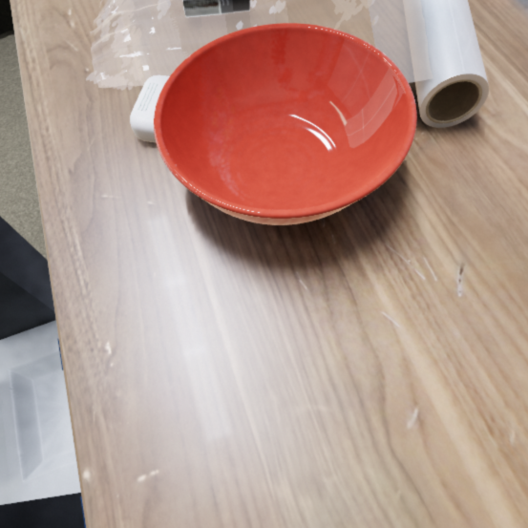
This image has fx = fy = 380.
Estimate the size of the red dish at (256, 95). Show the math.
True size: about 16.4 cm
Edges: (174, 176), (396, 65)
Size in the image = sqrt((396 - 174)^2 + (176 - 65)^2) = 248 px
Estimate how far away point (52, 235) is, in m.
0.282
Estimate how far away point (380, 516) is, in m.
0.202
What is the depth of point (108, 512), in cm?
21.1
